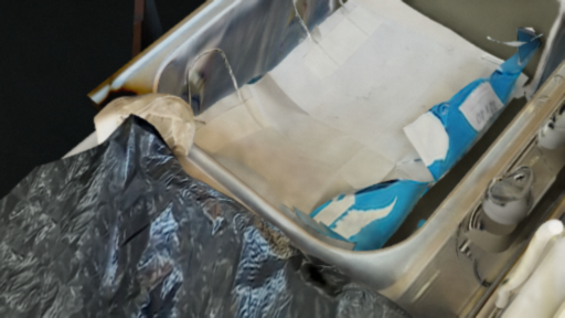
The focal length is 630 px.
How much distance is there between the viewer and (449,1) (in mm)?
999

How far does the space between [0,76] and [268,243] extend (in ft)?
5.36

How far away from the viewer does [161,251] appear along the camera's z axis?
65.8cm

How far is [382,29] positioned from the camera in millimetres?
1022

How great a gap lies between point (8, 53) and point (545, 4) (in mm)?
1704

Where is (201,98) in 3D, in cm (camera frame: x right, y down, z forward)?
(-11.7, -8.7, 91.5)

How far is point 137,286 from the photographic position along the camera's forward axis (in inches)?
25.48

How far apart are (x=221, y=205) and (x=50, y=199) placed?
0.19 meters

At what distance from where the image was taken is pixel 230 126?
0.88 metres

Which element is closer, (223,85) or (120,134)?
(120,134)

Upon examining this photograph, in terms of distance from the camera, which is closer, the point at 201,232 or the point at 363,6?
the point at 201,232

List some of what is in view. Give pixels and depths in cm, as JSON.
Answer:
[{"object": "chrome tap", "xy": [518, 184], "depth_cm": 59.9}]

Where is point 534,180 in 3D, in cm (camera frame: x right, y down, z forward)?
(26.7, 2.3, 66.9)

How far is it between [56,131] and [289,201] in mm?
1230

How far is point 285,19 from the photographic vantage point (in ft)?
3.18

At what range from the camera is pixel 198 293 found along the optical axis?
644 millimetres

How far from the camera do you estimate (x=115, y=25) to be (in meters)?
2.08
